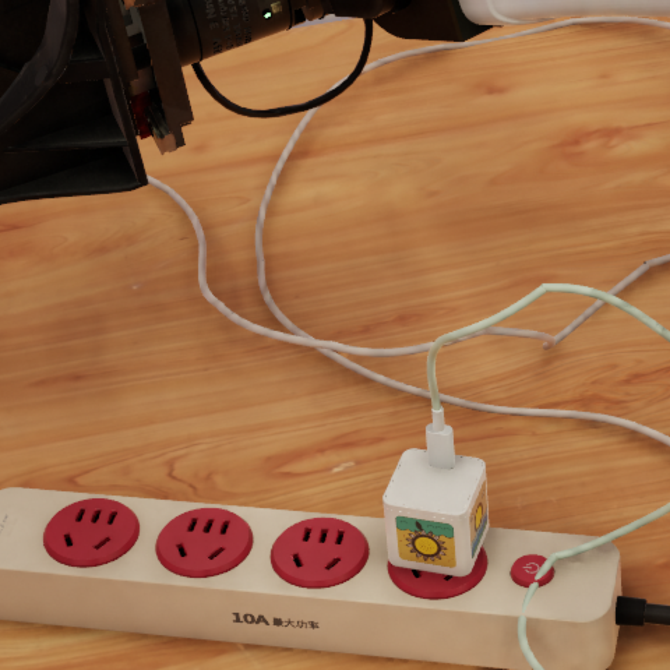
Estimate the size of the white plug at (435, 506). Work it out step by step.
Physical size ≈ 6.3 cm
Opposite edges: (435, 410), (435, 573)
Apparent size = 573 - 410 = 163 px
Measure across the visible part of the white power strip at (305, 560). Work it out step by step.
Physical size ≈ 5.3 cm
Opposite edges: (298, 648), (310, 512)
Apparent size = √((310 - 298)² + (648 - 512)²) = 137 px
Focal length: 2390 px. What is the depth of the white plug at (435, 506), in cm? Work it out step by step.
Depth = focal length × physical size / apparent size = 2390 × 6.3 / 163 = 92.4 cm
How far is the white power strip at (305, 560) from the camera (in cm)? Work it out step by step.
Depth = focal length × physical size / apparent size = 2390 × 5.3 / 137 = 92.5 cm
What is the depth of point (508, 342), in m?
1.04
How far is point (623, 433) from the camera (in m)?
0.98
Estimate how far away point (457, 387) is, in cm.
101.5
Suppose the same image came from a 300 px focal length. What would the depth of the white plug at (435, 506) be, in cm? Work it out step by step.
Depth = focal length × physical size / apparent size = 300 × 6.3 / 163 = 11.6 cm
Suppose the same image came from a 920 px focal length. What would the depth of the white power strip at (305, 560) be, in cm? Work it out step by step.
Depth = focal length × physical size / apparent size = 920 × 5.3 / 137 = 35.6 cm
